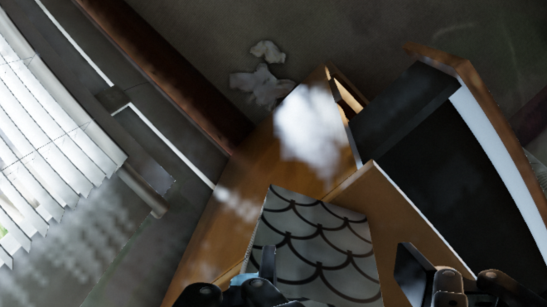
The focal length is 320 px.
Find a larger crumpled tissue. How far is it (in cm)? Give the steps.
Position in the image: (263, 84)
Opposite edges: (250, 100), (268, 69)
Size in pixels = √((268 − 250)² + (100 − 69)²) = 36 px
Actual size ≈ 12.2 cm
Distance from the camera = focal length × actual size ÷ size in pixels = 320 × 12.2 ÷ 36 = 108.4 cm
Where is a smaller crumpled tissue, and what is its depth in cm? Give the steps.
Position in the image: (272, 52)
Opposite edges: (255, 44), (285, 59)
Size in pixels = √((285 − 255)² + (59 − 44)²) = 34 px
Actual size ≈ 10.9 cm
Distance from the camera = focal length × actual size ÷ size in pixels = 320 × 10.9 ÷ 34 = 102.6 cm
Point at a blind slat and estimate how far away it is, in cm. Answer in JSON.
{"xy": [63, 160], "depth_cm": 49.1}
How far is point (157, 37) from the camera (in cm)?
102.8
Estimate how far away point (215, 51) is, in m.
1.034
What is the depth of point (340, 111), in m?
0.523
